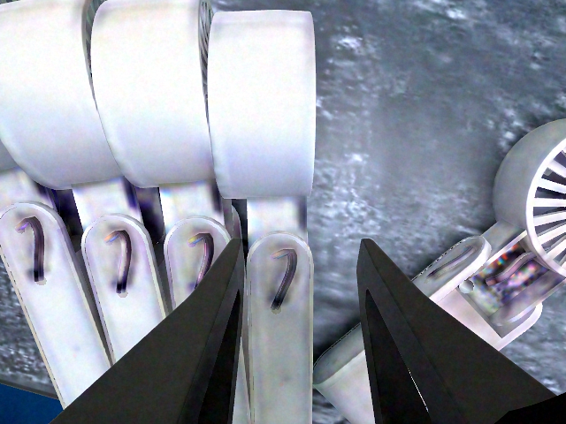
Q: Does the spot at pixel (529, 232) appear closer to the camera than the spot at pixel (187, 83) in this picture? Answer yes or no.
A: No
Q: The spot at pixel (394, 300) — depth? No need to be exact. Reply in plain English.
A: It's roughly 9 cm from the lens.
Q: Now find how far the spot at pixel (529, 232) is from the spot at pixel (83, 281). No need to be exact. Reply in plain English.
A: Around 17 cm, point to point.
Q: Depth comparison between the spot at pixel (546, 64) and the spot at pixel (304, 273): which is farther? Reply in plain English.
A: The spot at pixel (546, 64) is more distant.
